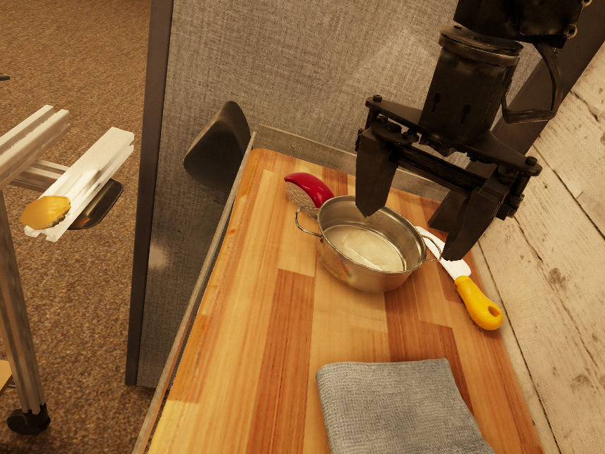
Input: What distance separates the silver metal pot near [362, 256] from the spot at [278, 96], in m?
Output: Around 0.205 meters.
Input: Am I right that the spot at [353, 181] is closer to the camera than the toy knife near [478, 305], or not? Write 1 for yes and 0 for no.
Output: 0
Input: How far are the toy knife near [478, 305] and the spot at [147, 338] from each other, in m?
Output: My estimate is 0.542 meters.
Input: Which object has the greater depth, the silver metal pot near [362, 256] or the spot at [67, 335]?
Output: The spot at [67, 335] sits farther back.
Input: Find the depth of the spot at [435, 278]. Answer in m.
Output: Close to 0.367 meters.
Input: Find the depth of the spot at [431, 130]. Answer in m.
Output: The depth is 0.206 meters.
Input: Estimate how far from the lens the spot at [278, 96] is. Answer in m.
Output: 0.452 meters or so.
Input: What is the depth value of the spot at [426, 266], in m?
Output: 0.376 meters.
